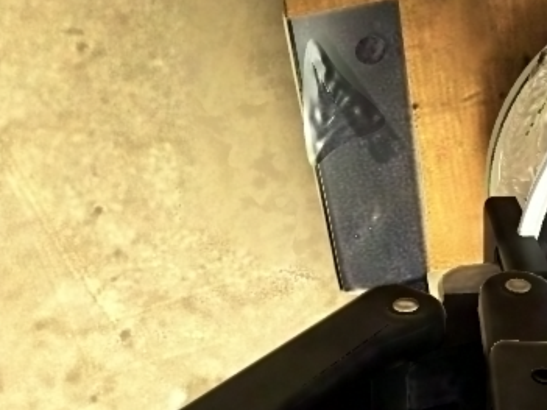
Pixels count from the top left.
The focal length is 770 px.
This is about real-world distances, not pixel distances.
distance the spot at <399, 28> to the spot at <429, 5>	0.011 metres
the spot at <253, 289> camera distance	0.271 metres
the spot at <429, 5> distance to camera	0.213 metres
the spot at <424, 55> or the spot at <5, 390> farther away	the spot at <5, 390>
viewer distance to the spot at <105, 114>	0.246 metres
straight-line distance the spot at <5, 390> to the spot at <452, 175>	0.170 metres
the spot at <399, 28> observed depth	0.216 metres
line length the spot at <424, 55> to the spot at <105, 114>	0.100 metres
